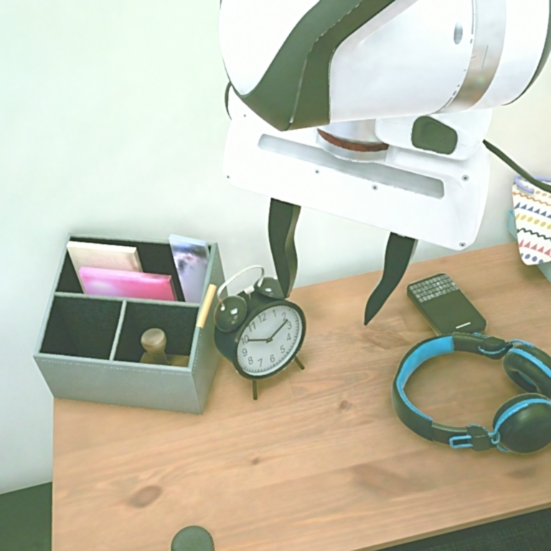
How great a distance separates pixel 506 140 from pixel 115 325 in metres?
0.51

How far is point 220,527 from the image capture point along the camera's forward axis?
725 mm

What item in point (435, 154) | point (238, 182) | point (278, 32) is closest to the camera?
point (278, 32)

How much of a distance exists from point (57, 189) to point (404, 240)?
43.6 centimetres

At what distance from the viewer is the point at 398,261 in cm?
58.2

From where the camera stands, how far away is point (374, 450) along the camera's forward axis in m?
0.77

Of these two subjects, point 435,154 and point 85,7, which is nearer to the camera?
point 435,154

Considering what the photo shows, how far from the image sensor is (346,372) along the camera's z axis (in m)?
0.85

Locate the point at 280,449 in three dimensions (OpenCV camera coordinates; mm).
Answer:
(6, 180, 783)

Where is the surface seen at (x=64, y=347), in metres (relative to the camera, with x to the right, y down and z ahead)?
(-0.241, 0.082, 0.867)

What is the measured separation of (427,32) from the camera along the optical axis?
0.37 m

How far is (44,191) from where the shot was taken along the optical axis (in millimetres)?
835

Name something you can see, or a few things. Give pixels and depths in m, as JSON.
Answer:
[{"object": "black handheld gadget", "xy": [455, 313], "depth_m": 0.879}, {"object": "black alarm clock", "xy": [252, 333], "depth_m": 0.784}, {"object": "light tan stick", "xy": [201, 323], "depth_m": 0.791}]

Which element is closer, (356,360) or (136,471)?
(136,471)

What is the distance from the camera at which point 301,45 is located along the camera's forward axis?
33.6 centimetres

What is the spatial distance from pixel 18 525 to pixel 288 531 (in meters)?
0.53

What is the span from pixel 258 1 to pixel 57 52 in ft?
1.45

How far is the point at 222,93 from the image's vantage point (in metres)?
0.80
